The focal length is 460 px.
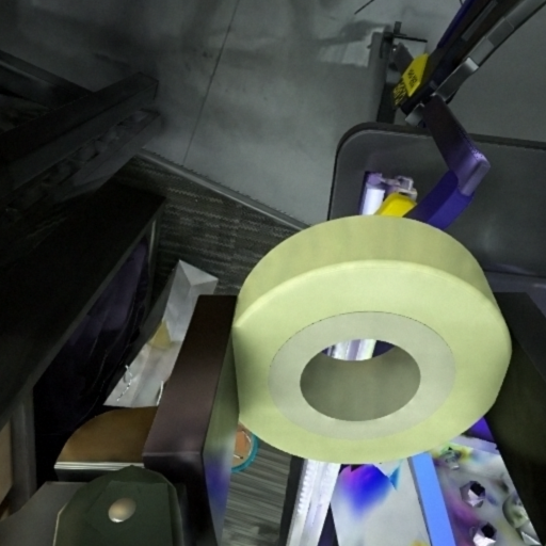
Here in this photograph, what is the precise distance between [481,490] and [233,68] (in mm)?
1002

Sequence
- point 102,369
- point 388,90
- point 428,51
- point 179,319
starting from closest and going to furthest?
point 388,90 < point 428,51 < point 102,369 < point 179,319

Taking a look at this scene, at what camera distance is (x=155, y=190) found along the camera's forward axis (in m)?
1.251

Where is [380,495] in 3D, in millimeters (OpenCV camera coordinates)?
(81, 167, 340)

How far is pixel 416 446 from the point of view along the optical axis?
0.287 ft

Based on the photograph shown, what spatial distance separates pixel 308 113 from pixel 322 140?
7.1cm

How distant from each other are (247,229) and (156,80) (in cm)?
42.6

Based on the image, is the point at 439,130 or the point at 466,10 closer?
the point at 439,130

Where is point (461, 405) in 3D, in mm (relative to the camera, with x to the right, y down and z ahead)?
(33, 24, 80)

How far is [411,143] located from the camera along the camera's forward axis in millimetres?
248

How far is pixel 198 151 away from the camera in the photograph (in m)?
1.183

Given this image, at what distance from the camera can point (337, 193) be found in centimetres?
26.8

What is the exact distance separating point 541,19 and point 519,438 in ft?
3.821

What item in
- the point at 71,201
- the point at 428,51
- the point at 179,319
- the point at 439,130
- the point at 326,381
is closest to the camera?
the point at 326,381

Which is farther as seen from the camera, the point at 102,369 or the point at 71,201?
the point at 102,369

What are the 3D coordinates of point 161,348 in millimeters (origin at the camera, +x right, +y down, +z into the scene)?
(-293, 200, 1235)

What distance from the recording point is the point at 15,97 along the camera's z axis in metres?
1.087

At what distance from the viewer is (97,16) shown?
1.047m

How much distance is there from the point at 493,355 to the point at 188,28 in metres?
1.132

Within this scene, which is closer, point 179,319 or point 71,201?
point 71,201

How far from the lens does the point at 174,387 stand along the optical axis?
0.063m

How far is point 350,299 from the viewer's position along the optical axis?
7.0 cm
